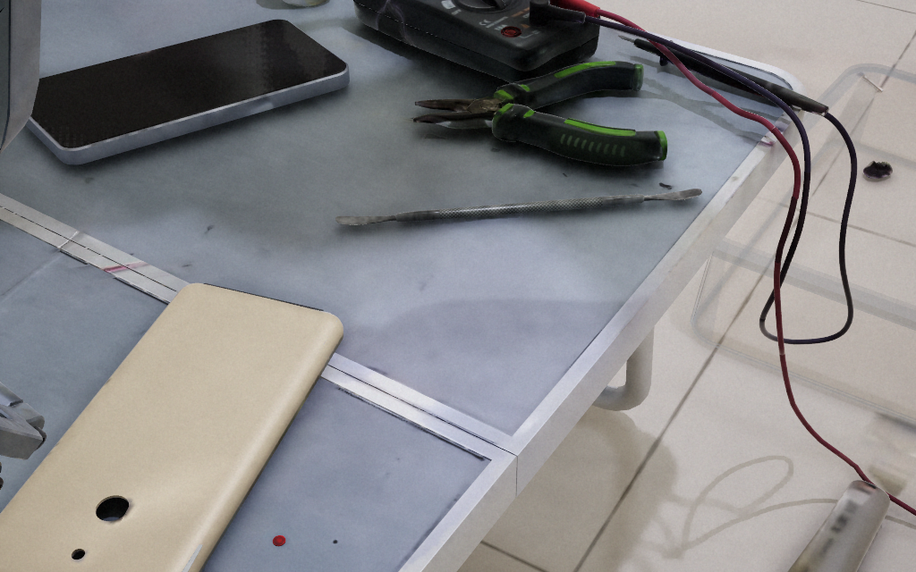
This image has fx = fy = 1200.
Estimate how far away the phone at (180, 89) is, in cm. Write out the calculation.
Actual span ≈ 15.3 cm
Opposite edges: (29, 129), (331, 51)
Apparent span = √((331 - 29)² + (129 - 51)²) = 312 px
Distance from the camera = focal length · actual span / apparent span = 1200 · 15.3 / 312 = 58.8 cm
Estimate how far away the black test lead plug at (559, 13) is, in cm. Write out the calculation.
Actual span ≈ 2.8 cm
Opposite edges: (529, 13), (584, 13)
Apparent span = 584 - 529 = 55 px
Distance from the camera = focal length · actual span / apparent span = 1200 · 2.8 / 55 = 61.1 cm
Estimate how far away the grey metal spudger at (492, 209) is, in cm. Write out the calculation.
Actual span ≈ 16.1 cm
Opposite edges: (337, 222), (701, 193)
Apparent span = √((701 - 337)² + (222 - 193)²) = 365 px
Distance from the camera = focal length · actual span / apparent span = 1200 · 16.1 / 365 = 52.9 cm
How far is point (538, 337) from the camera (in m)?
0.466
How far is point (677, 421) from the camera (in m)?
0.790
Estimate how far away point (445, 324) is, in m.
0.472
